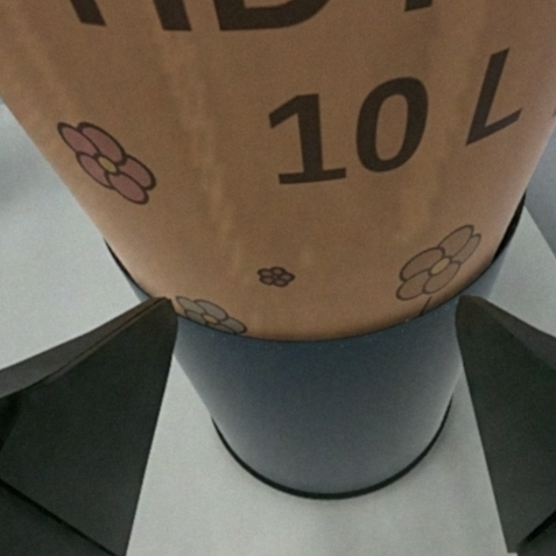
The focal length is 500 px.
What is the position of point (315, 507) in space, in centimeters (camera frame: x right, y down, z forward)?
(3.2, 19.6, 41.0)

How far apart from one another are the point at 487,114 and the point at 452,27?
3.2 centimetres

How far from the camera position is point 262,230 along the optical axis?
0.481ft

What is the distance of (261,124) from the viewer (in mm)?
115

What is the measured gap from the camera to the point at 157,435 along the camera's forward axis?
0.468 metres

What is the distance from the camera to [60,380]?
9.4cm

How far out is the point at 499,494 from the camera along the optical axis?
0.392ft

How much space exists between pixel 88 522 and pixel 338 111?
10.2cm

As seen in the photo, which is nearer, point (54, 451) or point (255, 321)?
point (54, 451)

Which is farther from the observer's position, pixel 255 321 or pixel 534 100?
pixel 255 321

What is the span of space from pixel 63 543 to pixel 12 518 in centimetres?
2.0

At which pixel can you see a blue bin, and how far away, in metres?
(316,435), 0.291 metres

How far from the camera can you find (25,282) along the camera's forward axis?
1.960 feet

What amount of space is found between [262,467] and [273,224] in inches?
11.91

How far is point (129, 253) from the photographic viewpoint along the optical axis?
0.195 m

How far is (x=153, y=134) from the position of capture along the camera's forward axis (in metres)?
0.124

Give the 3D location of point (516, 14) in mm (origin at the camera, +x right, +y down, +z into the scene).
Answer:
(50, -55, 104)

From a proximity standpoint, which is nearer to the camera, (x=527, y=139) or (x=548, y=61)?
(x=548, y=61)
